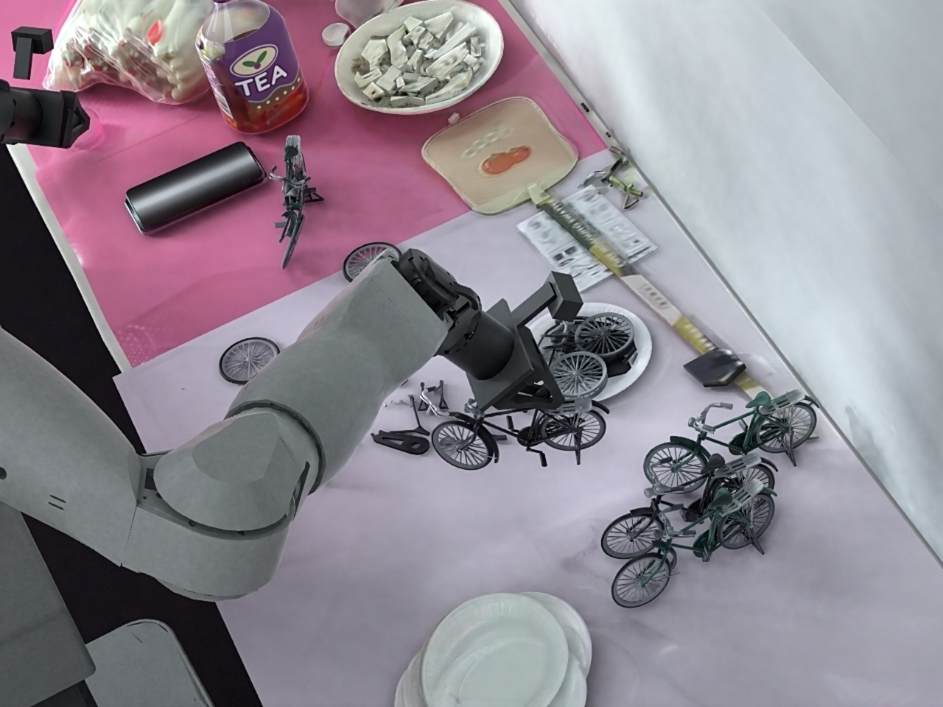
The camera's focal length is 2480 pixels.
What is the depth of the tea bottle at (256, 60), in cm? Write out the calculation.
Physical size ≈ 10.8 cm
Edges: (207, 78), (293, 47)
Size in pixels = √((293 − 207)² + (78 − 47)²) = 91 px
Depth = focal length × physical size ÷ size in pixels = 2480 × 10.8 ÷ 91 = 294.3 cm
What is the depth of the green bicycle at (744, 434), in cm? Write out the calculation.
Physical size ≈ 17.1 cm
Edges: (649, 450), (816, 422)
Size in pixels = √((816 − 649)² + (450 − 422)²) = 169 px
Depth = focal length × physical size ÷ size in pixels = 2480 × 17.1 ÷ 169 = 250.9 cm
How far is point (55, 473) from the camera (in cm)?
187.9
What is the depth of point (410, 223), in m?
2.832
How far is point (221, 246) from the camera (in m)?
2.867
